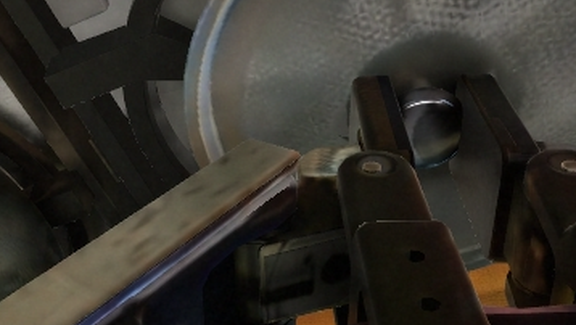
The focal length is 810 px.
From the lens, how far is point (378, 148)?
13.5 cm

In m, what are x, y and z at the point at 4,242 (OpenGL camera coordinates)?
(-0.066, -0.019, -0.185)

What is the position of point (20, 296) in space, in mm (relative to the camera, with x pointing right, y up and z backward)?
(-30, -15, -88)

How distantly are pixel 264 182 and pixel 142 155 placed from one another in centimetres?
12.3

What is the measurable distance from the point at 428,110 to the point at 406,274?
0.238ft

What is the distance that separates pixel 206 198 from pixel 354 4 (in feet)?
0.216

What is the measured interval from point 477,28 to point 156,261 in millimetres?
91

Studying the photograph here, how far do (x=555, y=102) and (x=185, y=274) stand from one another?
101 millimetres

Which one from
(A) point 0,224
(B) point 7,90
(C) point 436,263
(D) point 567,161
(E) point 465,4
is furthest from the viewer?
(B) point 7,90

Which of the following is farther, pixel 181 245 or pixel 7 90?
pixel 7 90

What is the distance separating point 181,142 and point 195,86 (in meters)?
0.066

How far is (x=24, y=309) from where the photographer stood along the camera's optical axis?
0.086 m

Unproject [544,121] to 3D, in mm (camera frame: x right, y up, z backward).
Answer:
(54, 9, -173)

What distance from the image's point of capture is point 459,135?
0.163 meters

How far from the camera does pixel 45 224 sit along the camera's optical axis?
0.679 feet

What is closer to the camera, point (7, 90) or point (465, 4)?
point (465, 4)

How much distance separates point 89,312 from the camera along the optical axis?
8.7 cm

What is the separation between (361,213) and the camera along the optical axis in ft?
0.363

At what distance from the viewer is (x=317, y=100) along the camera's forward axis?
16.9 cm

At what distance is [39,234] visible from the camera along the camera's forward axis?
0.201 metres

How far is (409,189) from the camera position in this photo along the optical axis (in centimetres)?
11.7

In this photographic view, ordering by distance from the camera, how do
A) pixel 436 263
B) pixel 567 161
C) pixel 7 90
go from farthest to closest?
pixel 7 90 > pixel 567 161 > pixel 436 263
